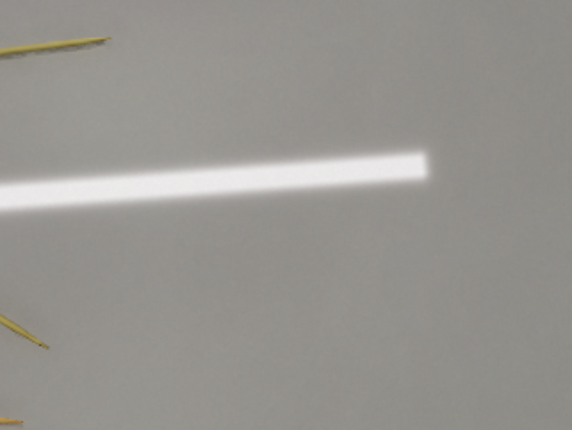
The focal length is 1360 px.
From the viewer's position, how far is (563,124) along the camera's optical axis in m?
0.319

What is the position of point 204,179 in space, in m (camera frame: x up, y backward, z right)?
(0.008, -0.312, -0.019)

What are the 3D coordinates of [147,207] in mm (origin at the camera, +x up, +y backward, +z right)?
(2, -310, -32)

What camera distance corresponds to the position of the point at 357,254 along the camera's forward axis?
0.308 meters

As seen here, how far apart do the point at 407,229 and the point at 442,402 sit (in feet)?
0.132

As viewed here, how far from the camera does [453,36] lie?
1.067 ft

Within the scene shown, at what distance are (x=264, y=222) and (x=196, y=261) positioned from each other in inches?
0.71

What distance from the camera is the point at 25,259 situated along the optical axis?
12.02 inches

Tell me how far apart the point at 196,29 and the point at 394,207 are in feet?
0.210

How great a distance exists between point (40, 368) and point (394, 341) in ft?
0.259

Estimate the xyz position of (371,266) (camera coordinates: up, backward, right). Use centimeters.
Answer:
(-1.2, -30.7, 1.9)

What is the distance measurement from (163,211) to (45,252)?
2.8 cm

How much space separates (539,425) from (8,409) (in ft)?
0.380

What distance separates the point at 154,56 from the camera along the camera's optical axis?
0.322 meters

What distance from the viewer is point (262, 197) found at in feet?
1.022

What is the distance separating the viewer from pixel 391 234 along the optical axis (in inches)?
12.18

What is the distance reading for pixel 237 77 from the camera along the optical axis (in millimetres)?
321

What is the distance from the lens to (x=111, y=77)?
320mm
